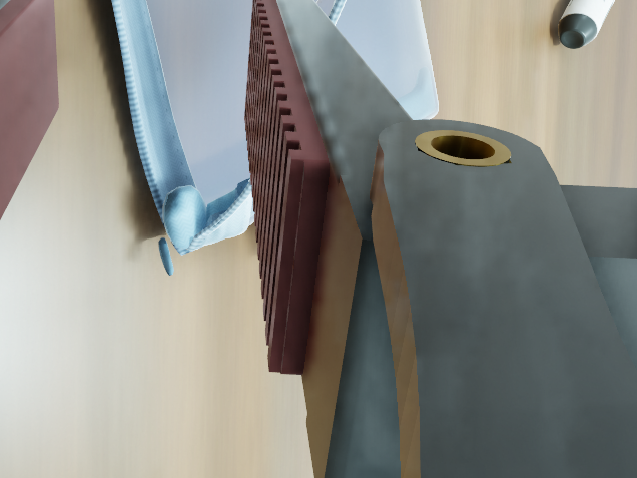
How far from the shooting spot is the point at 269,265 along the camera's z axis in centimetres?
7.6

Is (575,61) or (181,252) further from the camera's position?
(575,61)

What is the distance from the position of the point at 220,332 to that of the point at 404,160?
0.541 ft

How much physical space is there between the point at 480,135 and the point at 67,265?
0.132 meters

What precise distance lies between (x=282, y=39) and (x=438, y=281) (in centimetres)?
6.5

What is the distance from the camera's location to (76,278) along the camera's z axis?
170 mm

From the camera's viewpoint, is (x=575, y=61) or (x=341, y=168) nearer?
(x=341, y=168)

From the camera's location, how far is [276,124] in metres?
0.075

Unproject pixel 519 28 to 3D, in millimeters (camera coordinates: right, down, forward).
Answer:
(81, -86, 335)

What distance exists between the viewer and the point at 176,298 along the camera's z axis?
0.195m

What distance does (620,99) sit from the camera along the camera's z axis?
0.434 meters

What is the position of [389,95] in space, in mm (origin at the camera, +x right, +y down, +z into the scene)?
(7, -14, 76)

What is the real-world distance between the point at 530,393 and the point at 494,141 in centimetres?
2.6

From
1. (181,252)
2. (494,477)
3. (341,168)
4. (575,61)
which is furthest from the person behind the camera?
(575,61)

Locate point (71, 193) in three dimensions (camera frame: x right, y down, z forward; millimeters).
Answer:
(-54, -10, 167)

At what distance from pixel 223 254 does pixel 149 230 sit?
0.027 meters

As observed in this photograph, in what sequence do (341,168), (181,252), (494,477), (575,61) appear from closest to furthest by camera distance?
1. (494,477)
2. (341,168)
3. (181,252)
4. (575,61)

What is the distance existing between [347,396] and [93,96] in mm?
133

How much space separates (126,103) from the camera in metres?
0.177

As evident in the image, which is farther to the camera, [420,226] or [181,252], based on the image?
[181,252]

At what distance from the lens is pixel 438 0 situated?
28.3 centimetres

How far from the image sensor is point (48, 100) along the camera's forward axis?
0.385 ft

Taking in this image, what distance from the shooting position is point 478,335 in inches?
1.31
